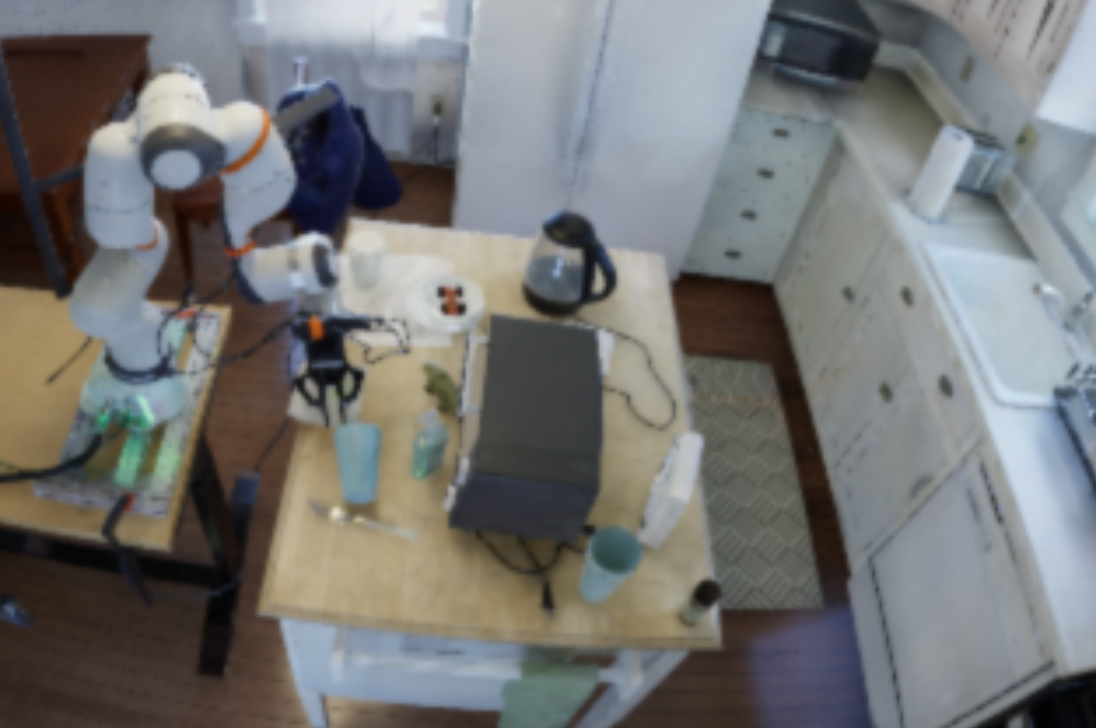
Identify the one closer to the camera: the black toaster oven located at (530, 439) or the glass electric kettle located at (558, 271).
black toaster oven
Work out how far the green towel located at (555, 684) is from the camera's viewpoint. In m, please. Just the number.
1.24
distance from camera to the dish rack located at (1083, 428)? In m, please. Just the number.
1.48
